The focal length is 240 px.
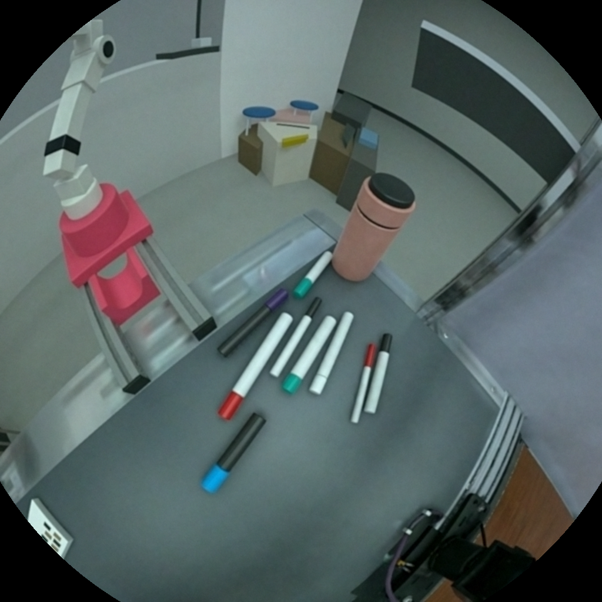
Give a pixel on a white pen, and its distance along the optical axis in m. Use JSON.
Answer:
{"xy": [315, 304], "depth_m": 0.311}

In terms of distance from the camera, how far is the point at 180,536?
157mm

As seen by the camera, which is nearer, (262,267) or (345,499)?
(345,499)

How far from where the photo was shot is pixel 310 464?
0.229 metres

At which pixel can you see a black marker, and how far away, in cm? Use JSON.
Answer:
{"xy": [256, 317], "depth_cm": 28.4}

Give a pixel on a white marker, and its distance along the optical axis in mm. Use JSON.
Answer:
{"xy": [233, 398], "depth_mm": 236}

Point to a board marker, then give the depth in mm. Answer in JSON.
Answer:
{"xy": [384, 344], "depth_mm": 298}

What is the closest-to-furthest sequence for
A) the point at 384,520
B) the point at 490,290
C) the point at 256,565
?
the point at 256,565 < the point at 384,520 < the point at 490,290

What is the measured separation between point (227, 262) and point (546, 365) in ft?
1.690

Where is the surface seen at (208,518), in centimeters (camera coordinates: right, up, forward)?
(-10.3, -24.3, 17.8)

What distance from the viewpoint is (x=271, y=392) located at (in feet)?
0.860

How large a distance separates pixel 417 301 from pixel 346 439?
0.234 m

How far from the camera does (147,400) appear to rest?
0.751 feet

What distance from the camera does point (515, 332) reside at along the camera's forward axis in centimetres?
25.3

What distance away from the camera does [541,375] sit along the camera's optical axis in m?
0.235

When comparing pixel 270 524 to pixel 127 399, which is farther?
pixel 127 399

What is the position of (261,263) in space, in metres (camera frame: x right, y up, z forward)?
(-0.056, 0.053, 0.340)

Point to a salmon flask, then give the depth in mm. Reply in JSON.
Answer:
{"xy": [367, 214], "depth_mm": 247}

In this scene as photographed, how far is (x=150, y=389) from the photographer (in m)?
0.235

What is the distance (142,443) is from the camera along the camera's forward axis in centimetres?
20.3

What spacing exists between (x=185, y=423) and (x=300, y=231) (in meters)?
0.322

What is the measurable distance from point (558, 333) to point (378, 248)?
290mm
